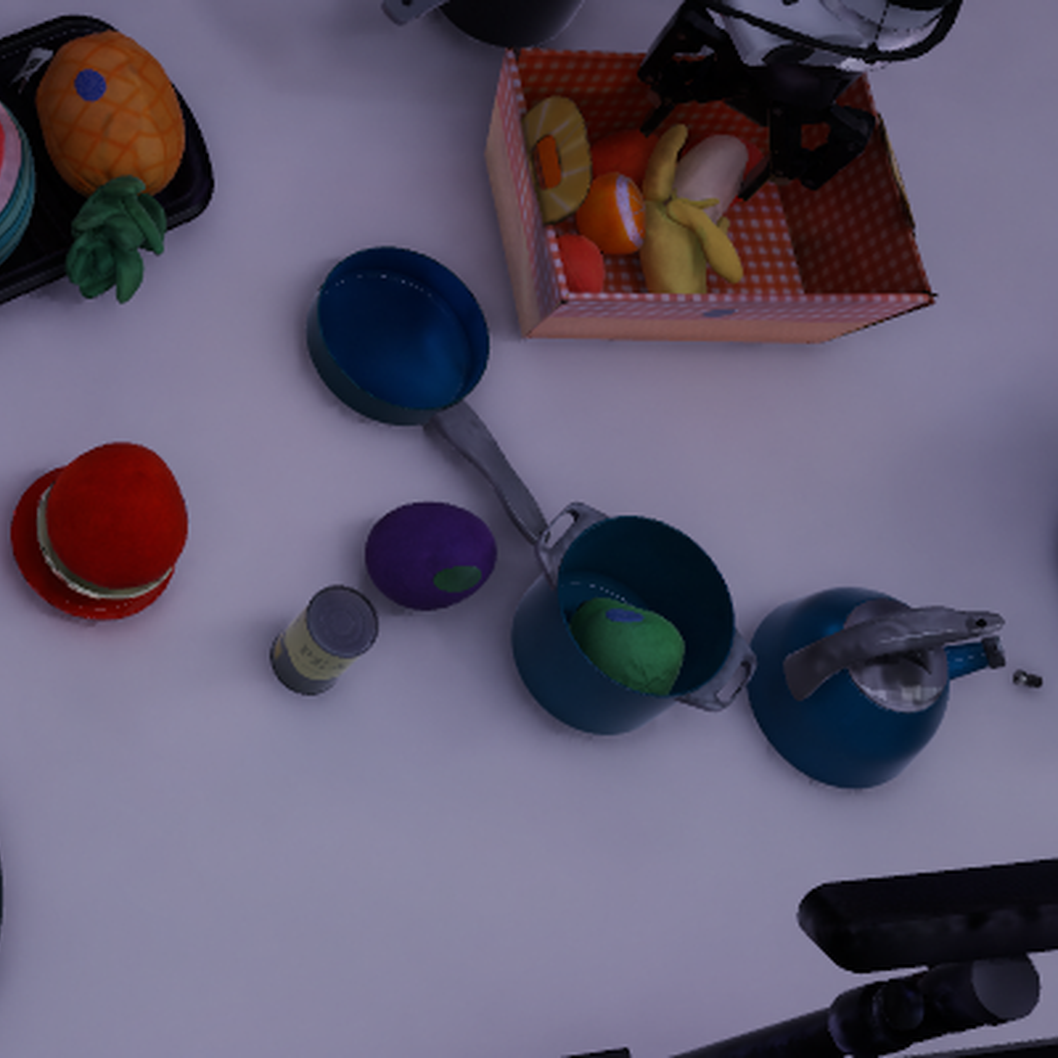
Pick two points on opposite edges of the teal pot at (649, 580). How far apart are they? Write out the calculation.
Real span ≈ 14.0 cm
Edge pixels: (524, 596), (756, 667)
Apparent span = √((756 − 524)² + (667 − 596)²) = 243 px
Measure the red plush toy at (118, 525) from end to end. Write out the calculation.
Real span ≈ 7.9 cm
Edge pixels: (89, 450), (142, 583)
Apparent span = √((142 − 89)² + (583 − 450)²) = 143 px
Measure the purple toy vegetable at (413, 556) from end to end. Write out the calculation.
Real span ≈ 7.7 cm
Edge pixels: (365, 556), (496, 556)
Apparent span = 496 − 365 = 131 px
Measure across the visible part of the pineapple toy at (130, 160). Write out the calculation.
Real span ≈ 7.4 cm
Edge pixels: (65, 179), (184, 146)
Apparent span = √((184 − 65)² + (179 − 146)²) = 123 px
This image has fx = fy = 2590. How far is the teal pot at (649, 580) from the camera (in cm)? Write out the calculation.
Depth = focal length × real span ÷ apparent span = 2590 × 14.0 ÷ 243 = 149.2 cm
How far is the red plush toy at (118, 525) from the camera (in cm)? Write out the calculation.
Depth = focal length × real span ÷ apparent span = 2590 × 7.9 ÷ 143 = 143.1 cm
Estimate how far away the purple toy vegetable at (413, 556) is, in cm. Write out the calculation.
Depth = focal length × real span ÷ apparent span = 2590 × 7.7 ÷ 131 = 152.2 cm
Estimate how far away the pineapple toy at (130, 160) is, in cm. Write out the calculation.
Depth = focal length × real span ÷ apparent span = 2590 × 7.4 ÷ 123 = 155.8 cm
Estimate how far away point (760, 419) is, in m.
1.68
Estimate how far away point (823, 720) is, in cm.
154.6
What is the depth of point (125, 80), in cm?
151.5
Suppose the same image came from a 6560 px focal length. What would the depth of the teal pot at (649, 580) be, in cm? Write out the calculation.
Depth = focal length × real span ÷ apparent span = 6560 × 14.0 ÷ 243 = 377.9 cm
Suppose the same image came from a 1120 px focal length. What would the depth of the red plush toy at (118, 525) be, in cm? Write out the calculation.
Depth = focal length × real span ÷ apparent span = 1120 × 7.9 ÷ 143 = 61.9 cm
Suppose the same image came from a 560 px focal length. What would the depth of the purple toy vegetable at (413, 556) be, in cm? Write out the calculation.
Depth = focal length × real span ÷ apparent span = 560 × 7.7 ÷ 131 = 32.9 cm
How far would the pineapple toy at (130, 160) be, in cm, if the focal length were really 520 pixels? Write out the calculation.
Depth = focal length × real span ÷ apparent span = 520 × 7.4 ÷ 123 = 31.3 cm
